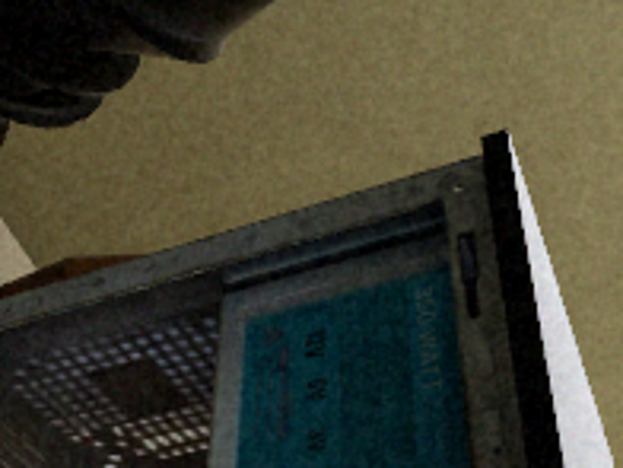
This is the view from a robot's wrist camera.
Depth estimate for point <360, 390>, please.
1) 21.0 inches 2) 9.7 inches
2)
Who's farther from the camera here, point <259, 103> or point <344, 440>?
1) point <259, 103> 2) point <344, 440>
1)
the camera and point <414, 358> more than 20 inches apart?
1) No 2) Yes
1)
Is point <163, 218> at a shallower depth than point <281, 300>?
1) Yes 2) No
2)
what is distance between point <414, 358> and point <561, 176>
1) 61.1 inches 2) 8.2 inches 3) 31.3 inches 4) 16.0 inches
4)
